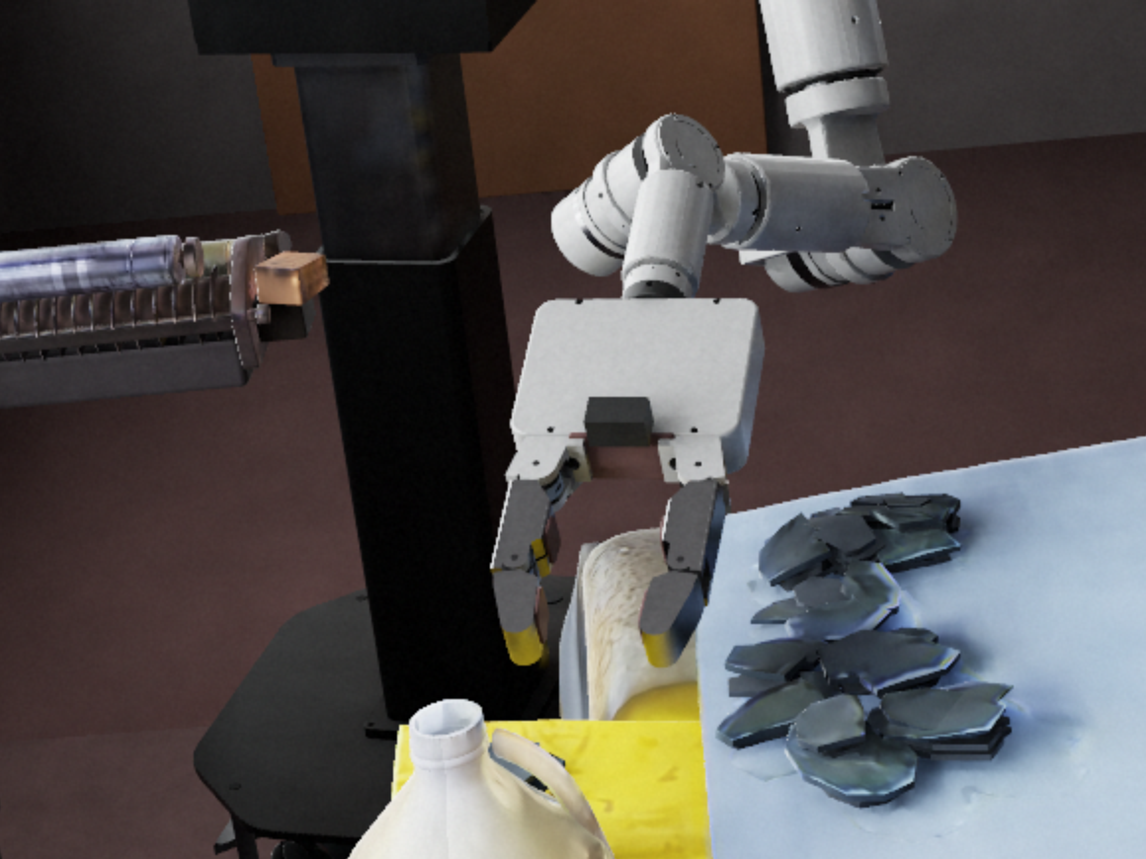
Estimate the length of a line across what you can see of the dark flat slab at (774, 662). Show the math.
True size ~ 5.3 cm
Endpoints: (725, 662), (805, 662)
Apparent size = 805 - 725 = 80 px
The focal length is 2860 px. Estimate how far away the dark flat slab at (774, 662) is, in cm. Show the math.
Depth = focal length * true size / apparent size = 2860 * 5.3 / 80 = 189.5 cm
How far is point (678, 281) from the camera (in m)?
1.961
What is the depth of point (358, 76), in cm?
258.9
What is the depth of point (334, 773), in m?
2.879
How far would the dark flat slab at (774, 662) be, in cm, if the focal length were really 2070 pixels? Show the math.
Depth = focal length * true size / apparent size = 2070 * 5.3 / 80 = 137.1 cm
